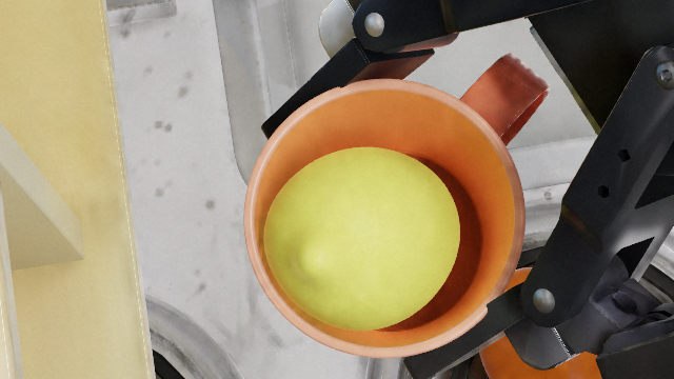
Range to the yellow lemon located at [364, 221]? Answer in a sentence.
From the lens, the yellow lemon located at [364, 221] is about 0.421 m away.
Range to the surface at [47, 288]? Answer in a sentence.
From the lens, the surface at [47, 288] is about 0.464 m away.
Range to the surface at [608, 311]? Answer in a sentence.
From the lens, the surface at [608, 311] is about 0.418 m away.
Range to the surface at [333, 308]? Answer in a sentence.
From the lens, the surface at [333, 308] is about 0.428 m away.
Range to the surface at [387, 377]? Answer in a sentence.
From the lens, the surface at [387, 377] is about 0.692 m away.
